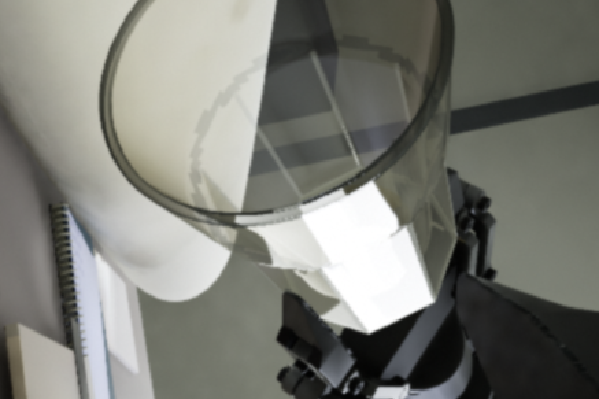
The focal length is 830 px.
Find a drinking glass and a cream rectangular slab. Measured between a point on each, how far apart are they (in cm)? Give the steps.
Drinking glass: at (307, 137), depth ≈ 28.1 cm
Cream rectangular slab: at (36, 364), depth ≈ 63.6 cm
Gap in the image plane ≈ 22.4 cm
Depth gap = 63.6 − 28.1 = 35.5 cm
Straight-line distance = √(gap in the image plane² + depth gap²) = √(22.4² + 35.5²) = 42.0 cm
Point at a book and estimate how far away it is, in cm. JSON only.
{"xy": [69, 295], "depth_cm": 85.3}
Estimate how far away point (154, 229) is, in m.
0.93
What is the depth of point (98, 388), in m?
0.88
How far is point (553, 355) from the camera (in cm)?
11.2
